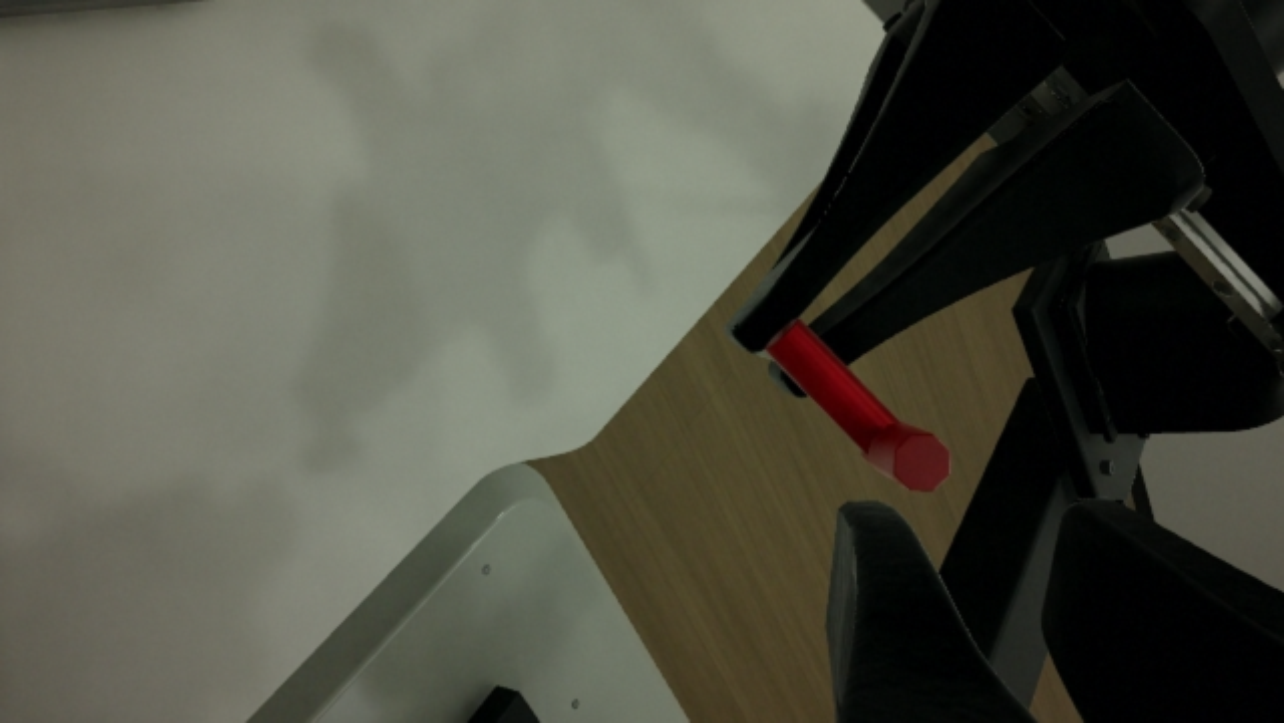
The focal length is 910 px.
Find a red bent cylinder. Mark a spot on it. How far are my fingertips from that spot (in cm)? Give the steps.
Where the fingertips would meet: pixel (967, 560), depth: about 11.9 cm
Red bent cylinder: pixel (889, 436), depth: about 15.0 cm
Forward = object depth - fingertip depth = 15.0 - 11.9 = 3.1 cm
Right of the fingertips: about -0.2 cm
Down from the fingertips: about -1.4 cm
Straight-line distance = sqrt(forward^2 + right^2 + down^2) = sqrt(3.1^2 + (-0.2)^2 + (-1.4)^2) = 3.4 cm
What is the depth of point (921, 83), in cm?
15.4
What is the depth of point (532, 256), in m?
0.36
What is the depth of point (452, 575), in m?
0.71
